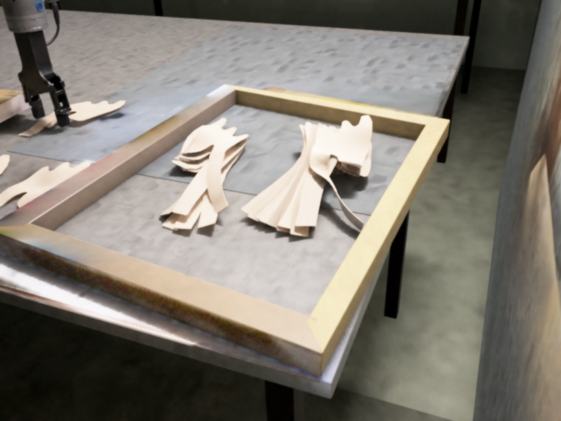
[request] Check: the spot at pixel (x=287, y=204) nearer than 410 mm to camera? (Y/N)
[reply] N
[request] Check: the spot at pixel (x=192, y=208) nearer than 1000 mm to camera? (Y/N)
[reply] Y
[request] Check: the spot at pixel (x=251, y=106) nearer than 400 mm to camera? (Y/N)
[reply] N
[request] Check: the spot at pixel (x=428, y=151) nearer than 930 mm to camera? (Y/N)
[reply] Y
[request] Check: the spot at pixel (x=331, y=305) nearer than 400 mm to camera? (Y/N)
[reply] N
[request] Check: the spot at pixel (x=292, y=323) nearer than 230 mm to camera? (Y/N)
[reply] N
